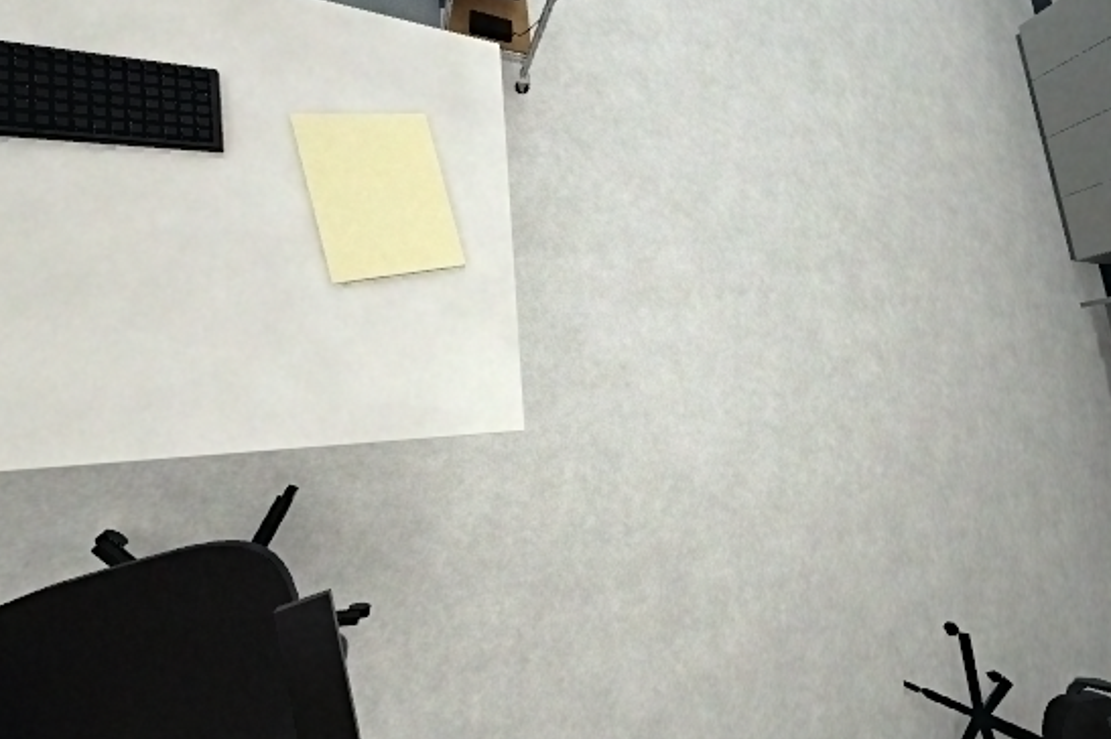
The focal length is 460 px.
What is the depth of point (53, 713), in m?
0.692
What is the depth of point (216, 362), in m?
0.640
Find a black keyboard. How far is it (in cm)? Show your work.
Pixel: (118, 114)
Edges: (31, 137), (41, 46)
Apparent size = √((41 - 31)² + (137 - 46)²) = 92 px
Real size ≈ 12.6 cm
Distance = focal length · real size / apparent size = 460 · 12.6 / 92 = 63.0 cm
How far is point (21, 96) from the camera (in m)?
0.592
